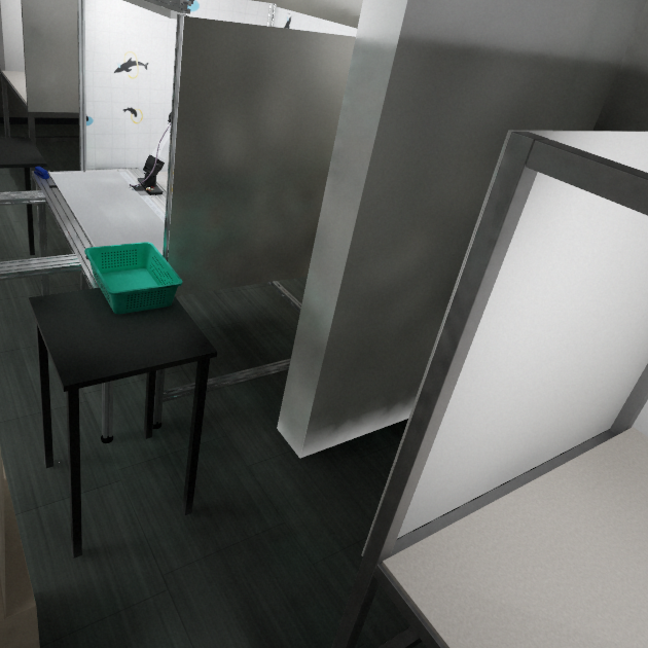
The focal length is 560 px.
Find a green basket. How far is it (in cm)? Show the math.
Position in the image: (133, 275)
Edges: (96, 282), (173, 269)
Apparent size = √((173 − 96)² + (282 − 269)²) = 78 px
True size ≈ 27.0 cm
Depth = focal length × true size ÷ apparent size = 560 × 27.0 ÷ 78 = 193.8 cm
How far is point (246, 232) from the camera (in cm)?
222.1
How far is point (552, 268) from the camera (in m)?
1.081
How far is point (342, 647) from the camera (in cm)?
138.9
